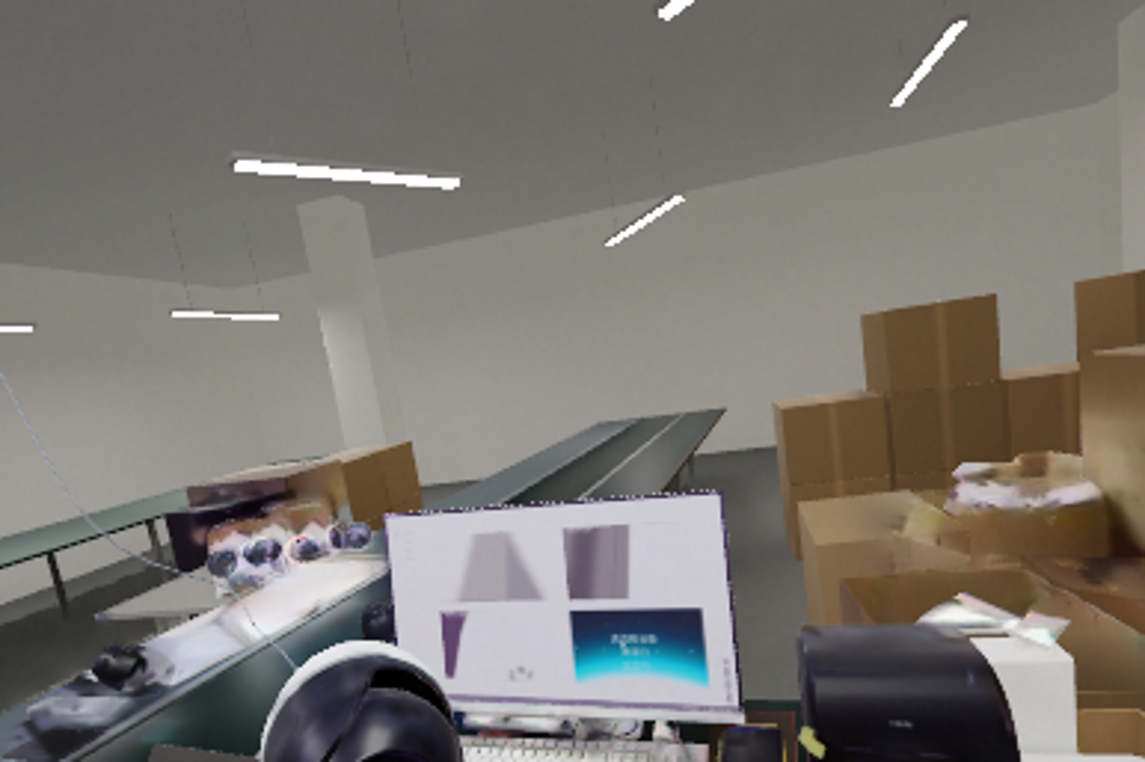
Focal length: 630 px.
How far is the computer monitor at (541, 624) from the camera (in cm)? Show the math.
Real size ≈ 55.0 cm
Endpoints: (394, 635), (735, 610)
Apparent size = √((735 − 394)² + (635 − 610)²) = 342 px
Distance from the camera = focal length × real size ÷ apparent size = 630 × 55.0 ÷ 342 = 101.3 cm
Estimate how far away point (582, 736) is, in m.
1.074
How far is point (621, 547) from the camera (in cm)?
91.7
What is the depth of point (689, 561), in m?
0.885
